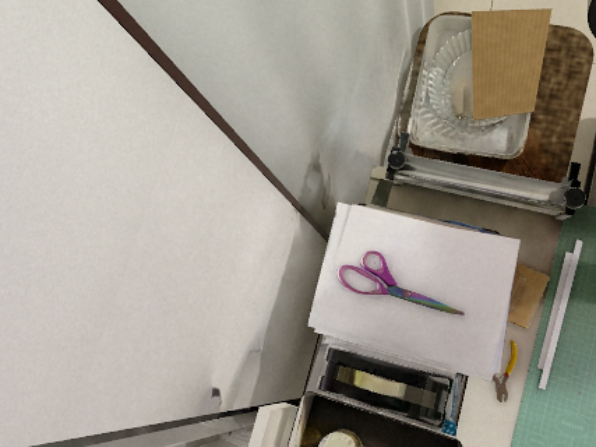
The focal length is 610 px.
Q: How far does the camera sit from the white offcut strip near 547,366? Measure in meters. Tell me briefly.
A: About 1.035 m.
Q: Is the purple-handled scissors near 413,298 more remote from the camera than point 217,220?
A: Yes
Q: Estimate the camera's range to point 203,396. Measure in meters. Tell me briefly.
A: The depth is 0.877 m.
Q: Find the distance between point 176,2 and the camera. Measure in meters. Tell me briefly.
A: Somewhere near 0.586 m.
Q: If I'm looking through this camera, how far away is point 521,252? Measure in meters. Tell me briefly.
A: 1.095 m, roughly.
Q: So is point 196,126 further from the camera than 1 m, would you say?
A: No
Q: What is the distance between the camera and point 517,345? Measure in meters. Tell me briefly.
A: Around 1.060 m.
